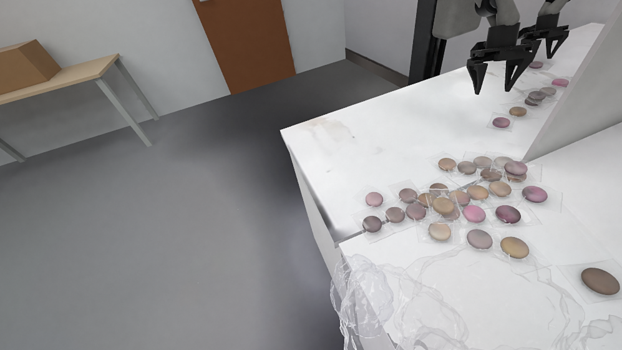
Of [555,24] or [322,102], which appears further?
[322,102]

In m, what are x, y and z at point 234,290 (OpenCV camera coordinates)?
(-0.409, 0.606, 1.245)

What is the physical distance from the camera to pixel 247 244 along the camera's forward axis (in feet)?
4.71

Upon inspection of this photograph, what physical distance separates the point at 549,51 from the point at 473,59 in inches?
22.96

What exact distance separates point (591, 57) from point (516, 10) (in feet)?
0.57

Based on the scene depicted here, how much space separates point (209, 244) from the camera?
147.9 centimetres

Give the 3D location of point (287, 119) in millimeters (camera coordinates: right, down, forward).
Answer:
(-253, -564, 2417)

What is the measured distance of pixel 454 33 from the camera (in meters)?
0.93

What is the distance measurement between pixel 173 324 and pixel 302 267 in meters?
0.69

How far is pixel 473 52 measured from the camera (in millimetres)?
577

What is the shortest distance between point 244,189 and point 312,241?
705 mm

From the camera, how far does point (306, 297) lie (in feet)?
3.82

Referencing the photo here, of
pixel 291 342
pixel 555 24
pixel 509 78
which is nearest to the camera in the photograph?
pixel 509 78

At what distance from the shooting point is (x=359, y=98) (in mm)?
2487

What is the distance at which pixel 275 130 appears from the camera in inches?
90.89

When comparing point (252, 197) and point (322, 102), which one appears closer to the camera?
point (252, 197)

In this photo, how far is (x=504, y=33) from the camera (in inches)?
20.66

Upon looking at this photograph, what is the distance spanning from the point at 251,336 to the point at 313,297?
324mm

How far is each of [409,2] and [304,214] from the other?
78.06 inches

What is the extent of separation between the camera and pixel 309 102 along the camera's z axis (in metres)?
2.61

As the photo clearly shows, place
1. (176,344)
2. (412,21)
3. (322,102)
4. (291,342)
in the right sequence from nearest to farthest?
1. (291,342)
2. (176,344)
3. (412,21)
4. (322,102)

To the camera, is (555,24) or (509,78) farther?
(555,24)

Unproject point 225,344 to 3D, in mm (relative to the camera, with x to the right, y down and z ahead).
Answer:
(-392, 768, 1074)
